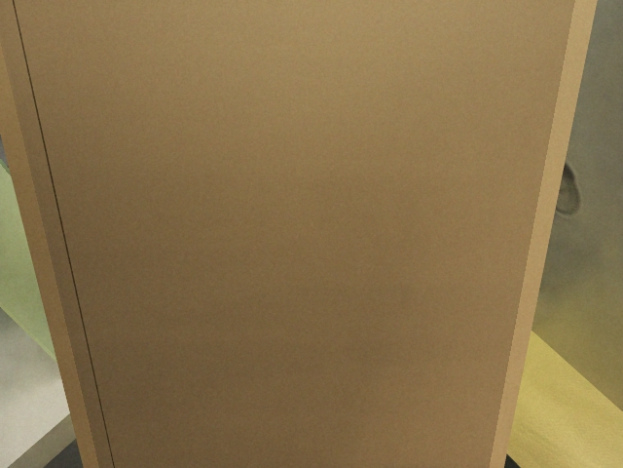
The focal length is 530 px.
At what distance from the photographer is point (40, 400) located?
0.266m

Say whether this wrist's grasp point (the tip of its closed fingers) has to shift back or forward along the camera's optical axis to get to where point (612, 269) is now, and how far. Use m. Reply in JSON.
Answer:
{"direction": "forward", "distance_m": 0.196}

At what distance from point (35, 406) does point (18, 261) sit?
0.252 ft

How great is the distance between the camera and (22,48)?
0.034m

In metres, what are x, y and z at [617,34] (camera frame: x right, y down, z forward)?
(0.124, -0.080, 0.213)

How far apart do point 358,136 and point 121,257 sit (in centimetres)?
2.0

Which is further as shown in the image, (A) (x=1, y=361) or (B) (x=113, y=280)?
(A) (x=1, y=361)

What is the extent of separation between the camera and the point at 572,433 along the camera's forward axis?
49.4 cm

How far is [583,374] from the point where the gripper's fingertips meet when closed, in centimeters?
35.9

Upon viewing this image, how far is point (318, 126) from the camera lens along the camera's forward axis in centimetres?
3.7

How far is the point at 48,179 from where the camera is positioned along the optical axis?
1.51 inches

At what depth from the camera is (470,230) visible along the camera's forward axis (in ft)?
0.131

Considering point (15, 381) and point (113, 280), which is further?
point (15, 381)

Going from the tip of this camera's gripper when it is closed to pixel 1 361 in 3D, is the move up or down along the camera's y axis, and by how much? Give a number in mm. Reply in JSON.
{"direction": "down", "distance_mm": 40}

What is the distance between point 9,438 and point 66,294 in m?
0.262

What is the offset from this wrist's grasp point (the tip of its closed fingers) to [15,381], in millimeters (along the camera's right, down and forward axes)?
(-158, 47, 187)

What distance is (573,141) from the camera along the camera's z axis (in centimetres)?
26.9

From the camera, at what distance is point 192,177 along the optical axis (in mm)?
38

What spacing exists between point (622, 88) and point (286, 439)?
23.5 centimetres

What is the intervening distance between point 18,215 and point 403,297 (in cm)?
23.9

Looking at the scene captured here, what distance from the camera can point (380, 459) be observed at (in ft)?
0.163

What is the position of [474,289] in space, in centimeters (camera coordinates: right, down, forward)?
(1.3, 0.4, 4.2)

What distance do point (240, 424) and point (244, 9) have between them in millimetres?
35

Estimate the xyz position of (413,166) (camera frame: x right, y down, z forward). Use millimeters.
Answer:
(7, -5, 38)
